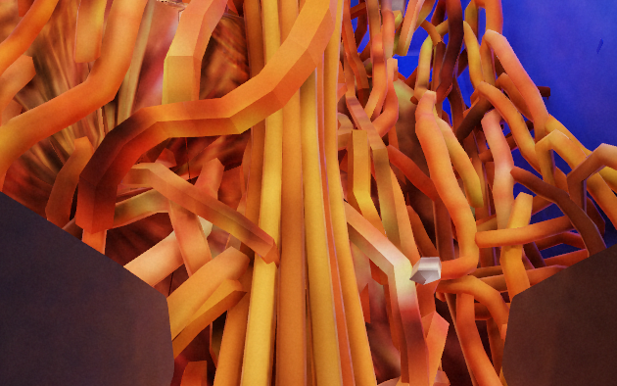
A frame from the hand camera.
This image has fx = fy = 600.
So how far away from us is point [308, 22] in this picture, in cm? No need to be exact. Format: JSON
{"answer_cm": 11}

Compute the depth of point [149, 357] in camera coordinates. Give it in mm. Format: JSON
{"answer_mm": 67}

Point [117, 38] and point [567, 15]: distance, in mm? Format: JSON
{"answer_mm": 154}

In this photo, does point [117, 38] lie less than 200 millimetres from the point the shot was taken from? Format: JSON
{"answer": true}

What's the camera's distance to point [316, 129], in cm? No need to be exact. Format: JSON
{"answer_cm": 13}

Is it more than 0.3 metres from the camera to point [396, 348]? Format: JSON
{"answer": false}

